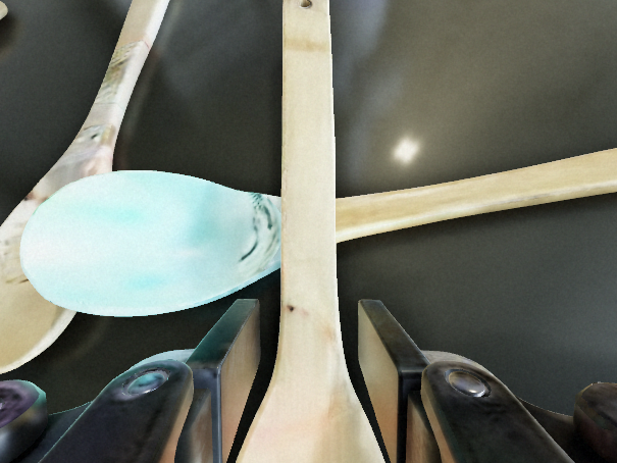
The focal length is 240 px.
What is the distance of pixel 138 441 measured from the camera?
0.026 metres

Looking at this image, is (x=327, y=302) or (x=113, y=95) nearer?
(x=327, y=302)

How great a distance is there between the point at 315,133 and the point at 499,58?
126 millimetres

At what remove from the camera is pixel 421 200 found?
102 mm

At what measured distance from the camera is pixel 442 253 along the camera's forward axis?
0.344ft

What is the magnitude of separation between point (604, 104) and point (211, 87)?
0.216 meters

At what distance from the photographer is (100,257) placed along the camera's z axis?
8.9 centimetres

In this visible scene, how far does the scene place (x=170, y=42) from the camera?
6.63 inches

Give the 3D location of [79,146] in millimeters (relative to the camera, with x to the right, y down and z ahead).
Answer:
(-126, -47, 133)

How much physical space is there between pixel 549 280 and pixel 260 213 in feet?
0.408

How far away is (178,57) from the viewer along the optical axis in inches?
6.39

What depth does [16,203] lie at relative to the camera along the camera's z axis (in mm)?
133

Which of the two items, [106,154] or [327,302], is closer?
[327,302]

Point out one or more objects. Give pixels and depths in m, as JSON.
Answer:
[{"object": "wooden utensil", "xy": [318, 431], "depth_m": 0.080}, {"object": "teal spoon", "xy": [197, 244], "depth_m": 0.109}]

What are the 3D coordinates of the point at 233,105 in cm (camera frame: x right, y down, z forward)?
(-4.5, -7.5, 14.4)

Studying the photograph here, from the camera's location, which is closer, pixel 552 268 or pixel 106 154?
pixel 552 268

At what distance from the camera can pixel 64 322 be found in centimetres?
9.8

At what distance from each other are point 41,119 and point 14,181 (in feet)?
0.145
